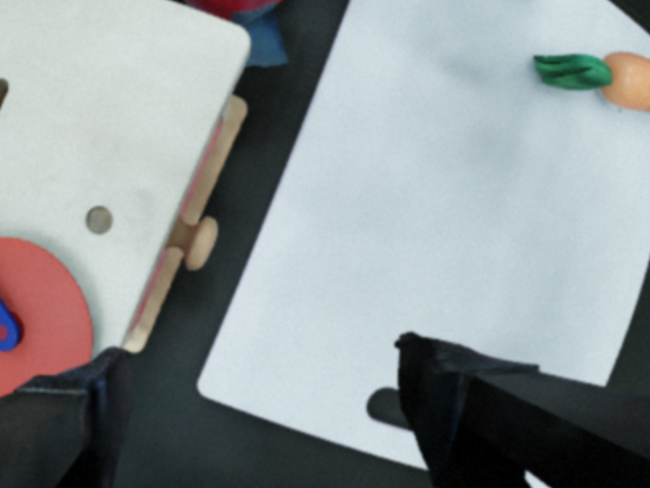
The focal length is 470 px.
> How long would a straight line from the toy cutter located at (12, 315) to the wooden box located at (107, 189) be (m)? Format: JSON
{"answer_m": 0.050}
> what depth is the point at (572, 59) at
Answer in m. Format: JSON
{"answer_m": 0.247}
> Which is nearer to us in this shot, the point at (126, 354) or the wooden box located at (107, 189)? Format: JSON
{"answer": "point at (126, 354)"}
> Okay, how far behind the point at (146, 53) does the point at (644, 156) sit (m)? Format: JSON
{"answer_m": 0.164}
> Report the depth value at the point at (298, 249). Answer in m. Format: JSON
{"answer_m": 0.249}
> Is the point at (221, 230) at a shallower depth than the toy cutter located at (12, 315)? Format: JSON
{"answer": false}
> Please compute the straight-line distance between the point at (298, 249) and the point at (146, 53). Answer in m. Format: JSON
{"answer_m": 0.139}
> I'm checking: the point at (365, 290) further than 0.6 metres from the camera? Format: JSON
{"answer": false}
